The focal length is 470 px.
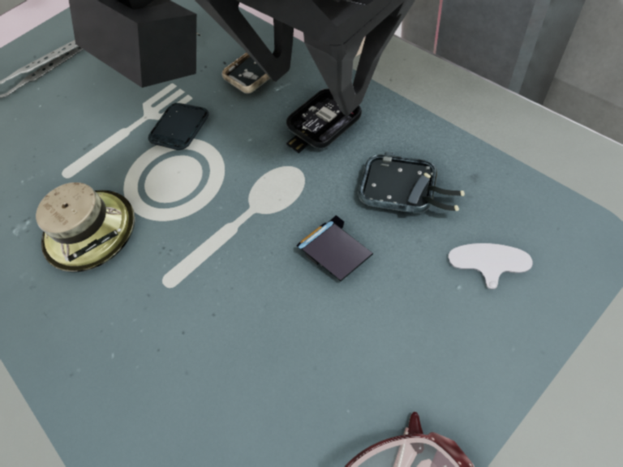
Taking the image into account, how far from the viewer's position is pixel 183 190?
306mm

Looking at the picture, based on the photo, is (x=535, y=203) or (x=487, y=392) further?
(x=535, y=203)

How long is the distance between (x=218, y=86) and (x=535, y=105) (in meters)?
0.225

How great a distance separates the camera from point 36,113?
1.190 ft

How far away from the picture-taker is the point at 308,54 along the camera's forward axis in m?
0.361

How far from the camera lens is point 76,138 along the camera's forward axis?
0.343 m

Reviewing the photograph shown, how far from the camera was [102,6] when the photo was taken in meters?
0.158

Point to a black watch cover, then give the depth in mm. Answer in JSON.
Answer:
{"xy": [172, 122], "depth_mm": 337}

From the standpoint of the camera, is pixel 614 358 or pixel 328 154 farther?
pixel 328 154

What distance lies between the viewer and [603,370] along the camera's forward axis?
0.723ft

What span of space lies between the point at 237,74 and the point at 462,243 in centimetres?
20.6

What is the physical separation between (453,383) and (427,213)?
98 millimetres

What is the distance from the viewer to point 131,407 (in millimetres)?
237

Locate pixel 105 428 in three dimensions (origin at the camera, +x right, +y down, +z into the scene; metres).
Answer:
(-0.103, 0.097, 0.233)

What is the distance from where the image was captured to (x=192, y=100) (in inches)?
13.77

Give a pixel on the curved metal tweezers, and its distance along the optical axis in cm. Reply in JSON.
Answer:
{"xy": [54, 62], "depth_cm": 39.1}

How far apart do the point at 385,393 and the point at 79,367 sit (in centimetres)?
16.3

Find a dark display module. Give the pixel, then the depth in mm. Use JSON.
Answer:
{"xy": [332, 250], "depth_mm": 264}

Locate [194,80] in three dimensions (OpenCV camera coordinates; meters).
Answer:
(-0.091, -0.118, 0.361)

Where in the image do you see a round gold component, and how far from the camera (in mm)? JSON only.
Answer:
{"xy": [107, 229], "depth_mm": 283}

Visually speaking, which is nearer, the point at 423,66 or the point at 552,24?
the point at 423,66
